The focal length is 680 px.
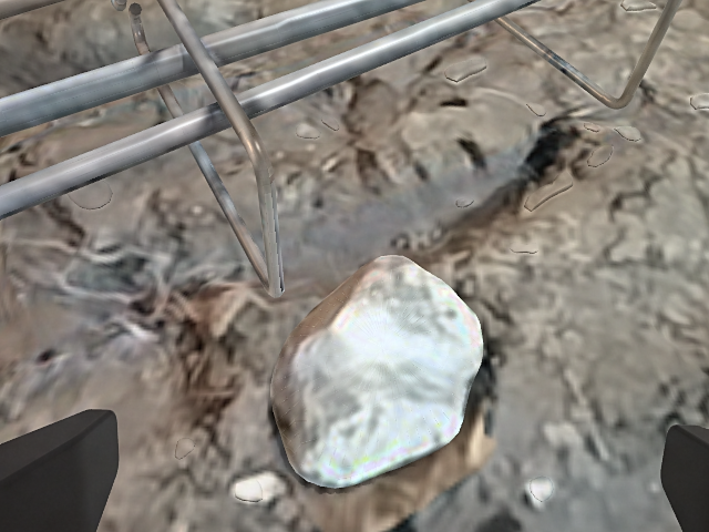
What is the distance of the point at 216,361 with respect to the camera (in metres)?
0.395

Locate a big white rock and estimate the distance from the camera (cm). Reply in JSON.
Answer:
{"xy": [350, 365], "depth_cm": 36.4}

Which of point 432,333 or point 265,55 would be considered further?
point 265,55

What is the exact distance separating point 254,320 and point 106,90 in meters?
0.202

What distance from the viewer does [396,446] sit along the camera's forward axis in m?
0.354

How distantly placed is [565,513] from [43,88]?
0.309 meters

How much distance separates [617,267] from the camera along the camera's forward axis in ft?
1.414

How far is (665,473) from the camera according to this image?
0.107 m

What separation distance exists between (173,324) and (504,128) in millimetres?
281

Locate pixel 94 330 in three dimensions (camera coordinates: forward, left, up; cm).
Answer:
(41.0, 15.7, -3.9)

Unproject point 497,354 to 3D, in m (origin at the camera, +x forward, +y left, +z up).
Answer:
(0.397, -0.084, -0.052)

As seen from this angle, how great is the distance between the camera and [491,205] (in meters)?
0.483

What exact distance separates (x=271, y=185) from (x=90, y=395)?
236 millimetres

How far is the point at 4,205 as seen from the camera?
0.193m

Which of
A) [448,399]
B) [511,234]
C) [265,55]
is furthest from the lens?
[265,55]

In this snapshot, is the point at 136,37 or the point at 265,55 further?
the point at 265,55

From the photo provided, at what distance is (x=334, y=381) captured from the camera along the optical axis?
36.0 centimetres

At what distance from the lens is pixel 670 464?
105 millimetres
